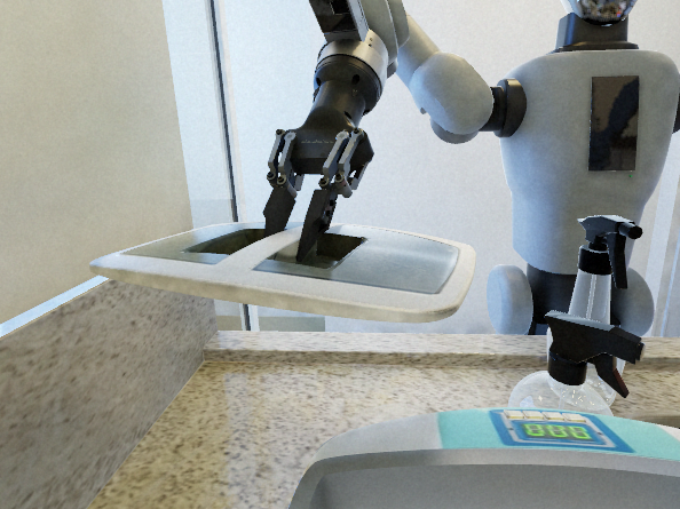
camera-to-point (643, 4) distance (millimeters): 1245
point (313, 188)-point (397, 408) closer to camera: point (397, 408)
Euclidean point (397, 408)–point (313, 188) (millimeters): 1666
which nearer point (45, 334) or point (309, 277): point (309, 277)
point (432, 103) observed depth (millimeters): 544
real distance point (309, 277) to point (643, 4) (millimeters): 2025
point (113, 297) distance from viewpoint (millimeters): 384
